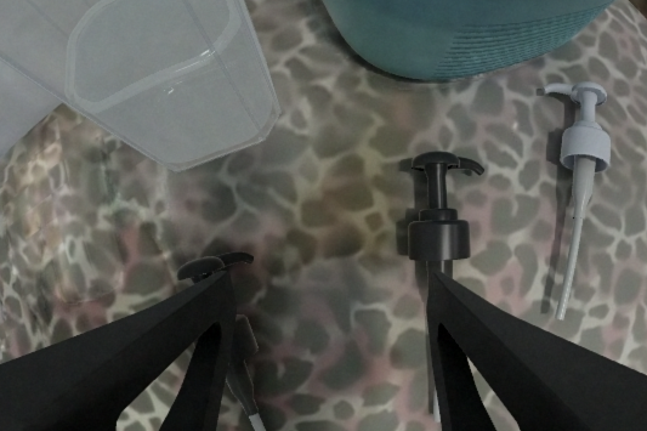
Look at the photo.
How do I reposition the tool tip sideways and up or down so it's aimed at the teal plastic basket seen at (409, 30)? Measure in inches. 1.3 inches right and 2.7 inches up, roughly.
how much further forward from the fingertips to the teal plastic basket
Measure in inches. About 3.7 inches.
Is pixel (379, 71) further left than the gripper is? Return a boolean. false
Would the gripper still be short of pixel (379, 71) after advancing 9.8 inches in the direction it points? Return a boolean. false
